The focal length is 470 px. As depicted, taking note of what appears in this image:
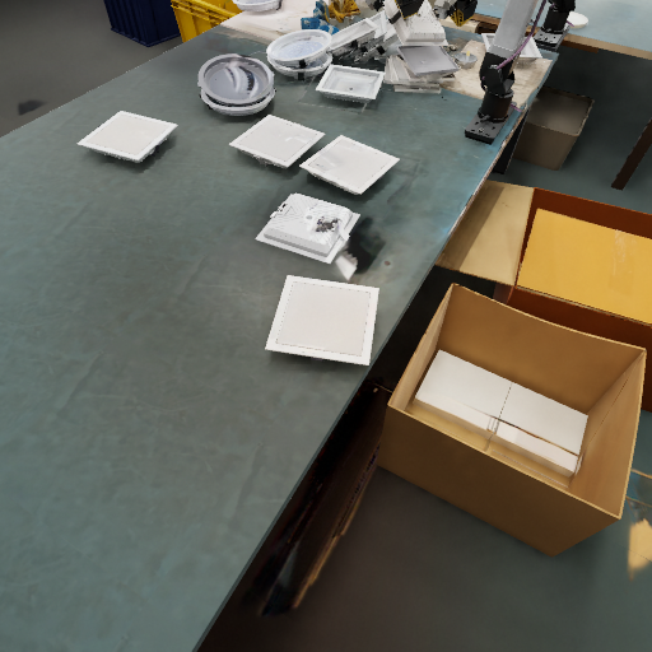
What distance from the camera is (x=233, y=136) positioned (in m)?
1.050

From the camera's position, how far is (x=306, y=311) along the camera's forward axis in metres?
0.698

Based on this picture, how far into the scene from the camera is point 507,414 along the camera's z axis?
112.6cm

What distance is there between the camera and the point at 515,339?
110.4 cm

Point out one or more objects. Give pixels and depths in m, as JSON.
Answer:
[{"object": "white square panel", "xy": [336, 327], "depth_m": 0.680}, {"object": "cardboard box", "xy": [433, 453], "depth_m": 0.906}, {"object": "square light", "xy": [329, 223], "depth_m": 0.839}, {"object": "round housing", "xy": [229, 73], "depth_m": 1.124}, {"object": "white rectangular block", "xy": [489, 394], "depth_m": 1.159}]

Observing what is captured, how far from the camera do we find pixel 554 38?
1405 mm

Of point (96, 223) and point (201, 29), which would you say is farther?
point (201, 29)

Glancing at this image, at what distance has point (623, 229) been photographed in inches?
51.16

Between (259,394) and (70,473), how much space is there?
24.7cm

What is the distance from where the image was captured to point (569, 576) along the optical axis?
0.950 m

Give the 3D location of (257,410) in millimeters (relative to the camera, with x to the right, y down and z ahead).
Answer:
(-92, 114, 631)

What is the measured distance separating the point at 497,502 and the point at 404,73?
41.51 inches

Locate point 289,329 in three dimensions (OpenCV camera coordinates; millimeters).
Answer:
(-52, 5, 676)

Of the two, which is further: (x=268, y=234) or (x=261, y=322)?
(x=268, y=234)

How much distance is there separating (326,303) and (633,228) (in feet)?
3.447

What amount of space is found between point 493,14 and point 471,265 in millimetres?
1063

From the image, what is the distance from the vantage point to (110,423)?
61.3cm

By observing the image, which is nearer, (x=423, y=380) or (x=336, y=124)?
(x=336, y=124)
